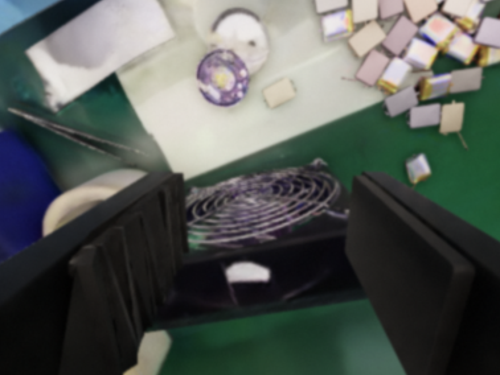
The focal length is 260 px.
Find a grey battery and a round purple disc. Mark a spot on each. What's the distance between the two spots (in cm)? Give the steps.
Grey battery: pixel (459, 82), depth: about 20.9 cm
Round purple disc: pixel (224, 73), depth: about 20.6 cm
Offset in the image plane: about 18.7 cm
Depth offset = 20.9 - 20.6 = 0.3 cm
Distance = sqrt(offset in the image plane^2 + depth offset^2) = sqrt(18.7^2 + 0.3^2) = 18.7 cm
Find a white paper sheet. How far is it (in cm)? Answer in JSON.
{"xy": [94, 34], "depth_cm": 20.8}
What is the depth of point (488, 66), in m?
0.21
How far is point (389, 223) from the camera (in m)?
0.06
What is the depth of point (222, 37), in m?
0.20
